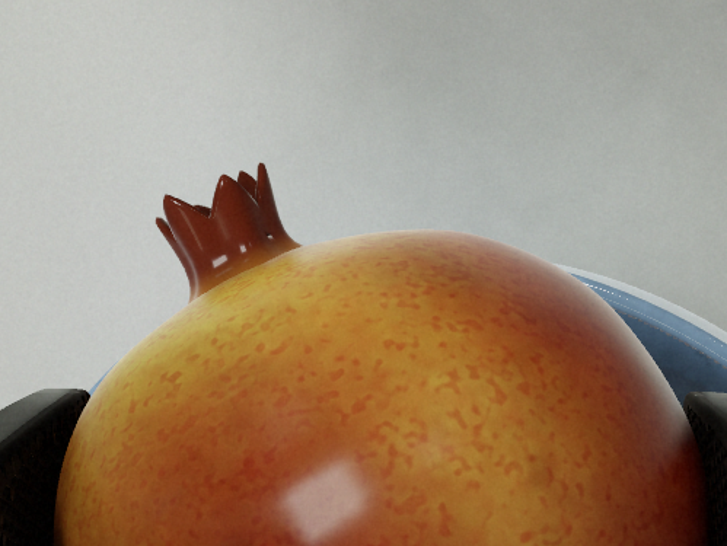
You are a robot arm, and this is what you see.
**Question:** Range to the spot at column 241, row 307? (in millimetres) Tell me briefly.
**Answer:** It's about 143mm away.

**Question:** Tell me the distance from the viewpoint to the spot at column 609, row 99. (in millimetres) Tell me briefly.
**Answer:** Around 315mm.

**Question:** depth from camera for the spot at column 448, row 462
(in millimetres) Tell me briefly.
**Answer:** It's about 127mm away.

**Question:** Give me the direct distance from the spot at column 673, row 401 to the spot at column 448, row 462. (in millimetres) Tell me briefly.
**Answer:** Somewhere around 37mm.

